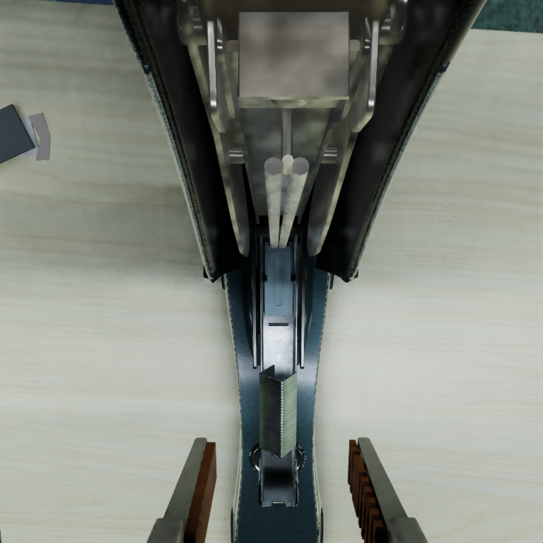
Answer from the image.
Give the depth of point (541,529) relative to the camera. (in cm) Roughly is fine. 24 cm
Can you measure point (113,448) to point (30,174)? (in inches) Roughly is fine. 6 in
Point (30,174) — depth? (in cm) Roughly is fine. 19 cm
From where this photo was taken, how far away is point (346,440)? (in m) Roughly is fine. 0.23 m
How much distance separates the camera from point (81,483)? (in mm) 232 mm
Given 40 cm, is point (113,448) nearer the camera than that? Yes
